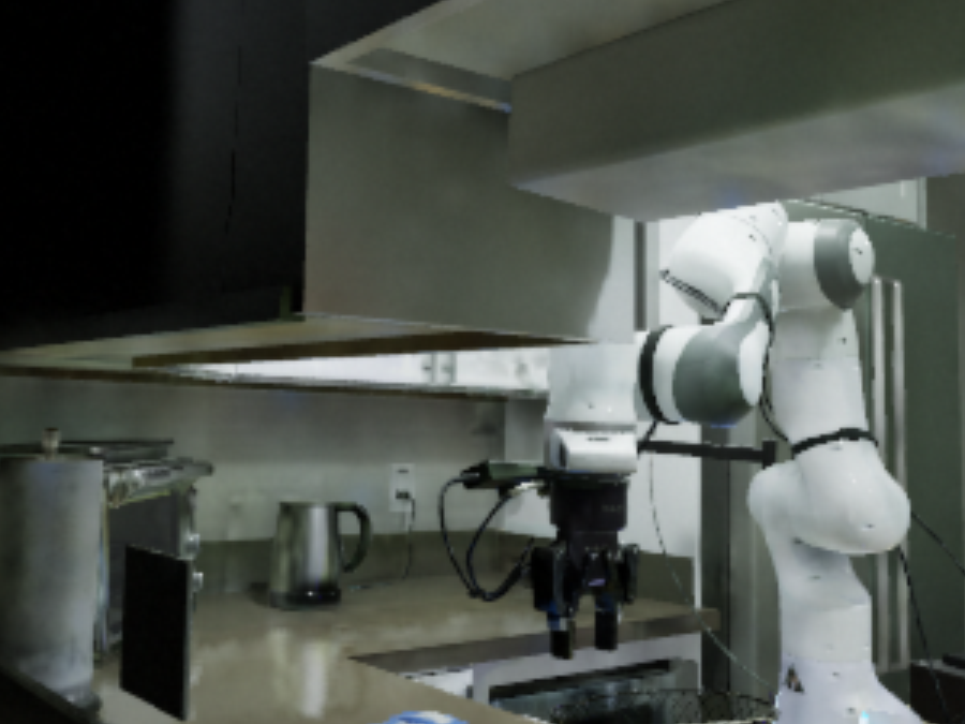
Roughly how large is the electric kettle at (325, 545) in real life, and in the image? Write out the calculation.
Physical span ≈ 18.5 cm
Opposite edges: (273, 545), (369, 545)
Apparent span = 369 - 273 = 96 px
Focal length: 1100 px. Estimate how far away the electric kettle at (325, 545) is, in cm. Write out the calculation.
Distance from the camera = focal length × physical span / apparent span = 1100 × 18.5 / 96 = 212.0 cm
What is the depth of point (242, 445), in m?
2.367
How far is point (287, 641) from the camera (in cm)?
181.3
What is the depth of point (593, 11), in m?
0.644
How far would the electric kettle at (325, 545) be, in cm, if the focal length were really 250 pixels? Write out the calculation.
Distance from the camera = focal length × physical span / apparent span = 250 × 18.5 / 96 = 48.2 cm
